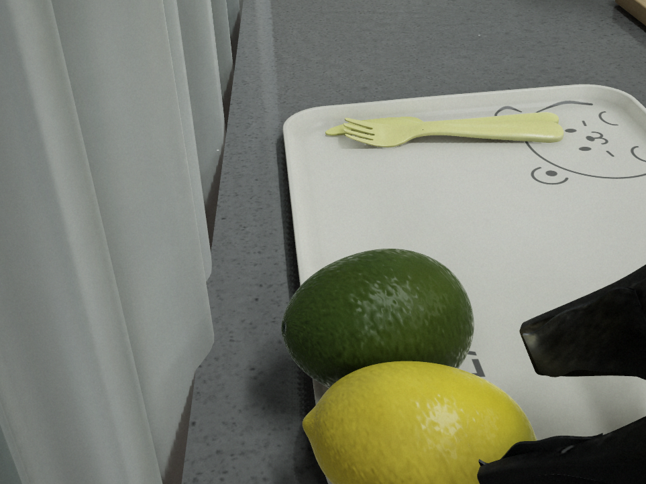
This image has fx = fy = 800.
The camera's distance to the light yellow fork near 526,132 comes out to 21.8 in.
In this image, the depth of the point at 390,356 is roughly 12.6 in.
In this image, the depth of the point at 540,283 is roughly 16.7 in.
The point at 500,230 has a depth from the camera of 18.4 in.
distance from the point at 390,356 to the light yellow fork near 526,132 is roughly 11.4 in
